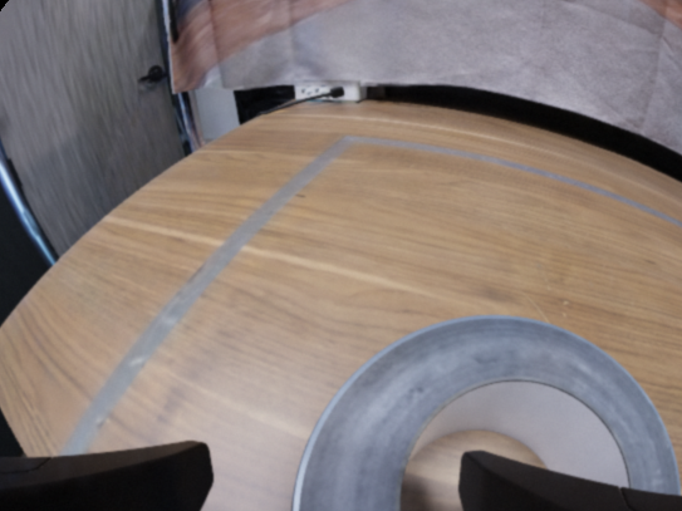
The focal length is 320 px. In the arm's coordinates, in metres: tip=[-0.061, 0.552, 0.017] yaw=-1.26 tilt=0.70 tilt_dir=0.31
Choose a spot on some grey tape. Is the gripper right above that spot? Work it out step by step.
Grey tape: at (526, 379)
Spot straight below the gripper: (340, 493)
Gap right in the image ≈ 0.063 m
Gap up in the image ≈ 0.035 m
Image right, in the arm's axes = (cos(yaw), sin(yaw)) = (cos(-1.26), sin(-1.26)) = (0.306, -0.952)
Image up, in the arm's axes = (-sin(yaw), cos(yaw)) = (0.952, 0.306)
Move = gap right × image right + gap up × image up = 0.063 × (0.306, -0.952) + 0.035 × (0.952, 0.306) = (0.053, -0.049) m
Goal = tip + move = (-0.061, 0.552) + (0.053, -0.049) = (-0.008, 0.503) m
Distance to move = √(0.053² + (-0.049)²) = 0.072 m
Lined up (within 0.02 m)? 0.072 ≥ 0.02, so no
